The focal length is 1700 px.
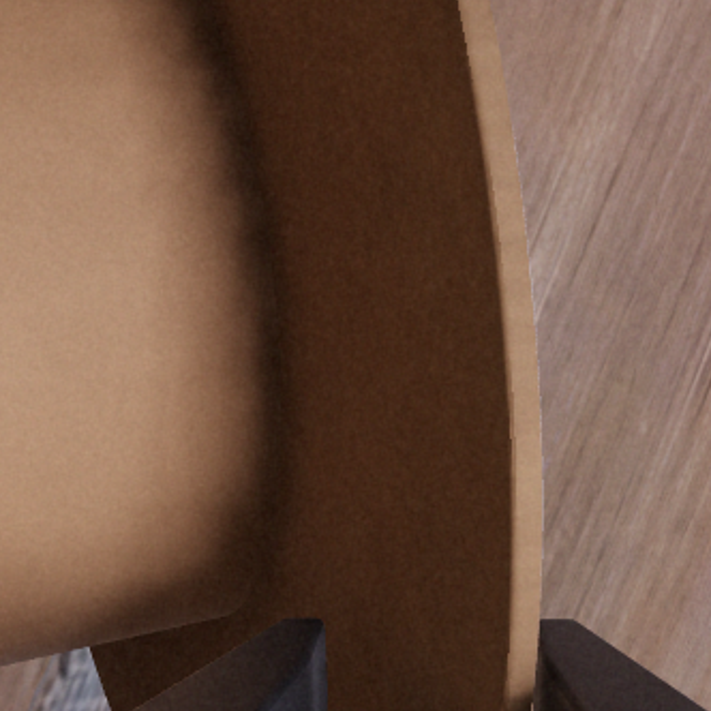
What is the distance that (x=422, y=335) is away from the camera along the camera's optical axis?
5.79 inches

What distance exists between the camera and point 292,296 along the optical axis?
0.18 metres

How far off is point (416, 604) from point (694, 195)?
0.35m

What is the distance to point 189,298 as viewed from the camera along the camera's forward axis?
0.580 feet

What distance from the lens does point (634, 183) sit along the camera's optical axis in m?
0.47

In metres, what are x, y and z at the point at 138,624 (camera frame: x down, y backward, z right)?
(0.032, -0.202, -0.026)

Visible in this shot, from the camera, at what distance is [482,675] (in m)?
0.15

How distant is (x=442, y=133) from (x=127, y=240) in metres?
0.05

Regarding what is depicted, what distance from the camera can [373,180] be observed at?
0.15m

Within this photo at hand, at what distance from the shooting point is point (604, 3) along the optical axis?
0.44 m

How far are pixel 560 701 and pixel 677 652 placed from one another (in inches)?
16.34

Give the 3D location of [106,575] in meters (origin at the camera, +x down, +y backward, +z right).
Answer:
(0.024, -0.188, -0.027)

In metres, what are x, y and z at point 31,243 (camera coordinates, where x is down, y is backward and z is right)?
(-0.011, -0.170, -0.032)

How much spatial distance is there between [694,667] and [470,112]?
44.7 centimetres

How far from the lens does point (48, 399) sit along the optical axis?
6.81 inches

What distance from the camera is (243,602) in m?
0.21
